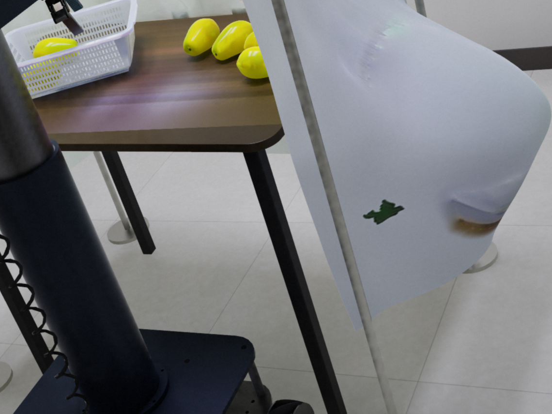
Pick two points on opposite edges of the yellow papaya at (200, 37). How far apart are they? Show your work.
Physical size ≈ 10.0 cm
Edge pixels: (189, 55), (212, 19)
Size in the image = √((212 − 189)² + (55 − 19)²) = 43 px
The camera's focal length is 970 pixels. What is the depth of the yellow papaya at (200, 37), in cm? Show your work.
Depth = focal length × physical size ÷ size in the image = 970 × 10.0 ÷ 43 = 225.6 cm
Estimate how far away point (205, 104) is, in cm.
195.6
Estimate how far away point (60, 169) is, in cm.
169.5
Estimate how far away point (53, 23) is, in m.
2.373
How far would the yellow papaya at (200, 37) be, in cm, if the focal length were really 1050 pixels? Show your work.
Depth = focal length × physical size ÷ size in the image = 1050 × 10.0 ÷ 43 = 244.2 cm
